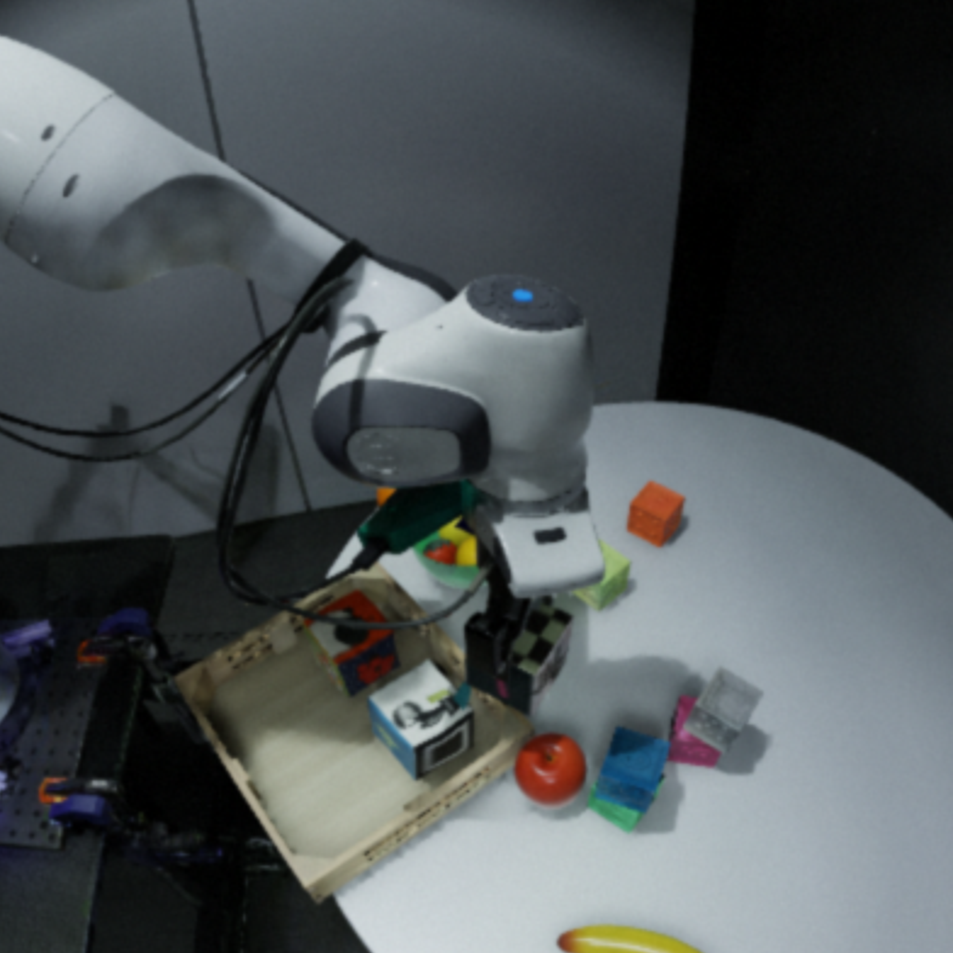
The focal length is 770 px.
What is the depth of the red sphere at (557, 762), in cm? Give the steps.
Real size ≈ 7.4 cm
Endpoints: (524, 797), (577, 743)
Apparent size = sqrt((577 - 524)^2 + (797 - 743)^2) = 76 px
Depth = focal length * real size / apparent size = 770 * 7.4 / 76 = 75.0 cm
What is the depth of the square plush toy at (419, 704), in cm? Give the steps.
Real size ≈ 10.3 cm
Endpoints: (401, 674), (452, 759)
Apparent size = sqrt((452 - 401)^2 + (759 - 674)^2) = 99 px
Depth = focal length * real size / apparent size = 770 * 10.3 / 99 = 80.1 cm
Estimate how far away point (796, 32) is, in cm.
115.6
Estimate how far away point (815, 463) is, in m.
1.09
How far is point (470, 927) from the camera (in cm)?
69.2
